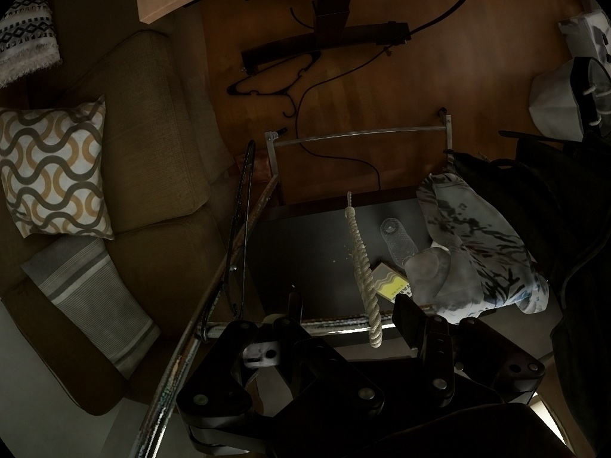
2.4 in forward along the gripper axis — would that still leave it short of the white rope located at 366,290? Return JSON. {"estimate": true}
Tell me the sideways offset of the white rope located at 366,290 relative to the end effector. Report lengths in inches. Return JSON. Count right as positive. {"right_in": 1.6}
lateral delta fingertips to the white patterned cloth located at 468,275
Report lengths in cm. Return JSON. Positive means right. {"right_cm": 17.7}
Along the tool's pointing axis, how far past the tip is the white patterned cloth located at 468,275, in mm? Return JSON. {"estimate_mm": 101}
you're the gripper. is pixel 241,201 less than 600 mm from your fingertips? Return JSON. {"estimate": true}
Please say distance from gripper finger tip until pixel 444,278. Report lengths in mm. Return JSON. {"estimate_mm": 199}
